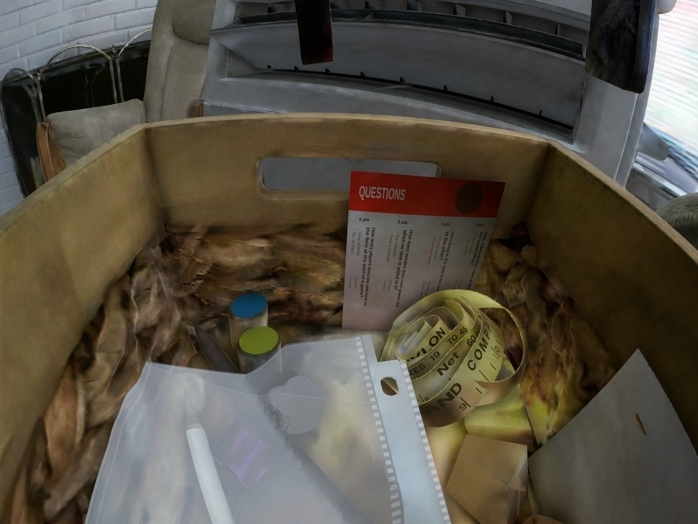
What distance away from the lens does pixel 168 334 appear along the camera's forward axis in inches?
5.49

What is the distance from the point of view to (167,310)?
13.6 cm

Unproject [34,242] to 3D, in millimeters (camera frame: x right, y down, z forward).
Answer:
(-82, -5, 65)

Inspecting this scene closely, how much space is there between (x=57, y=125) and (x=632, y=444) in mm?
1039

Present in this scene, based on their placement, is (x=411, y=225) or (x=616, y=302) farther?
(x=411, y=225)

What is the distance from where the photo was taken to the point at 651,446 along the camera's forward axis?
0.06 metres

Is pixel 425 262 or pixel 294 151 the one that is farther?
pixel 425 262

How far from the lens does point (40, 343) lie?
66mm

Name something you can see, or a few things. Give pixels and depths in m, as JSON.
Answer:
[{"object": "yellow tape measure", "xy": [452, 356], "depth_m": 0.125}, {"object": "quiz card", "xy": [424, 254], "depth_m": 0.154}, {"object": "dark pointed strip", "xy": [214, 352], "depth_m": 0.156}]

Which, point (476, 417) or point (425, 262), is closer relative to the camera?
point (476, 417)

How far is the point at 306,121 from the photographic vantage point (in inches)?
4.89

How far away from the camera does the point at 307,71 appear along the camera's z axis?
0.37 metres

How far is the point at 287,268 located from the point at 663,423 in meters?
0.16

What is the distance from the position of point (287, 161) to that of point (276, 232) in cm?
20.8

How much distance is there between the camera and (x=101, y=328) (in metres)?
0.09

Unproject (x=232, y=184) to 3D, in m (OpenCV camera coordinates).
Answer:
(-0.049, -0.032, 0.139)

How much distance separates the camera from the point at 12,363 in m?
0.06

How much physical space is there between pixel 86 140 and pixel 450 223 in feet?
3.09
